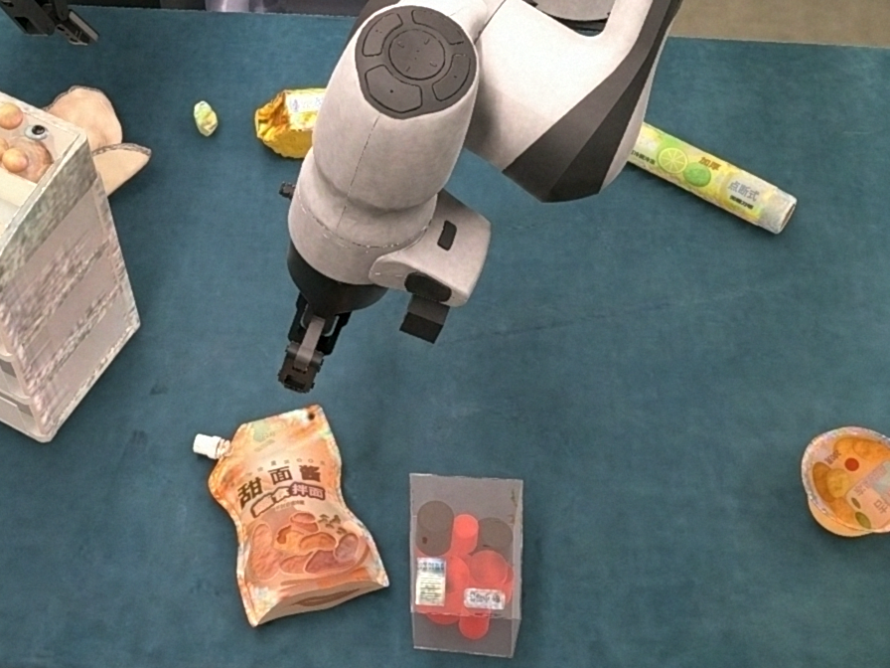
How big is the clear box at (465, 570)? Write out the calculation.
Real size ~ 13.1 cm
Edge pixels: (465, 477), (465, 653)
Size in the image = 653 - 477 = 176 px
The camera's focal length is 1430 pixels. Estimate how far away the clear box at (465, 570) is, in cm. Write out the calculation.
Distance = focal length * real size / size in the image = 1430 * 13.1 / 176 = 106.4 cm
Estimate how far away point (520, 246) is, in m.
1.281
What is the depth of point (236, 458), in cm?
114.5
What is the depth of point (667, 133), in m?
1.353
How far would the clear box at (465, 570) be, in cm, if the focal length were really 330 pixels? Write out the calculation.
Distance = focal length * real size / size in the image = 330 * 13.1 / 176 = 24.6 cm
